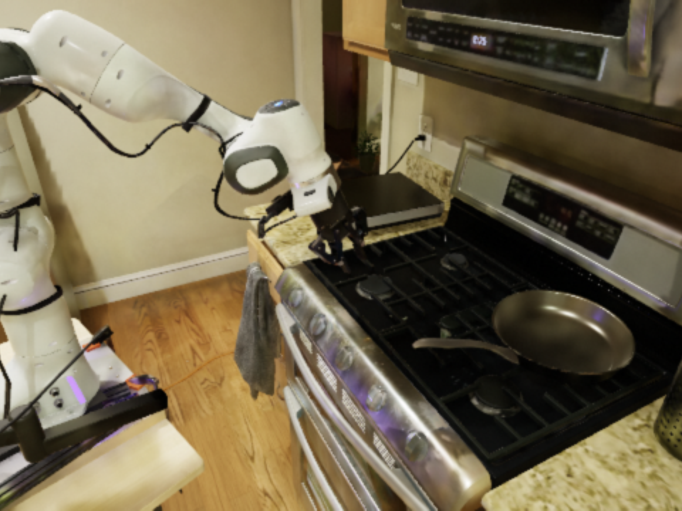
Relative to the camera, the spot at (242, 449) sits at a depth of 198.0 centimetres.
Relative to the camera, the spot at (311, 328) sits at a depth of 114.1 centimetres.
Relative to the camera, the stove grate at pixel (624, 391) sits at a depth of 92.4 centimetres.
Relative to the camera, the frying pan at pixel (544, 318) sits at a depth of 111.3 centimetres.
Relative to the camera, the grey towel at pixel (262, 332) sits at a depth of 160.8 centimetres.
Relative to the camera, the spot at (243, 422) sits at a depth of 209.7 centimetres.
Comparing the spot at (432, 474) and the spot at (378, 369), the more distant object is the spot at (378, 369).
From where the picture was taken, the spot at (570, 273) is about 117.3 centimetres away.
